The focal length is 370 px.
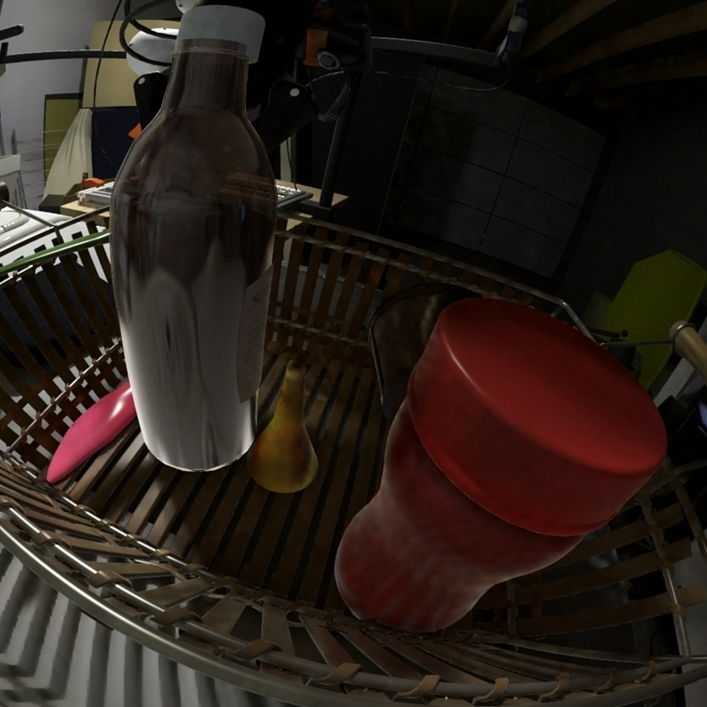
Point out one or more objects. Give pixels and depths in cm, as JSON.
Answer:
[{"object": "bottle", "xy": [188, 384], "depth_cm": 12.9}, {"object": "basket", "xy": [444, 698], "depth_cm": 4.9}]

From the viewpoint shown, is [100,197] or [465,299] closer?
[465,299]

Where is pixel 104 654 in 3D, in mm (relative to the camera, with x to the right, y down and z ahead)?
(-97, 117, 83)

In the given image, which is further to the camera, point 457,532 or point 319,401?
point 319,401

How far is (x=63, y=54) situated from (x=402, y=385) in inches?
48.11

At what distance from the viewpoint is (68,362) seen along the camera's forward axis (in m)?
0.164

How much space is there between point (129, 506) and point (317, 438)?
0.367 ft

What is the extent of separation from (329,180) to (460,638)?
3.145ft

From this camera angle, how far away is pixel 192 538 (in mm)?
136

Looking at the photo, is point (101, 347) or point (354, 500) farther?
point (101, 347)

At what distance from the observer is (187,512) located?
15.0 cm

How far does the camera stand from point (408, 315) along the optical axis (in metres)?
0.196

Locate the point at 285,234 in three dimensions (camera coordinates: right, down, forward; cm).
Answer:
(-4.8, -8.6, 25.0)

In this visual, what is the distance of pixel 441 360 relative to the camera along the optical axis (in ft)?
0.232

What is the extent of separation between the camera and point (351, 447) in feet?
0.666

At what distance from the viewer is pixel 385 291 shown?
25.6 cm

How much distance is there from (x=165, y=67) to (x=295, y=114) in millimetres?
662

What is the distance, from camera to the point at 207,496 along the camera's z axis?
156mm
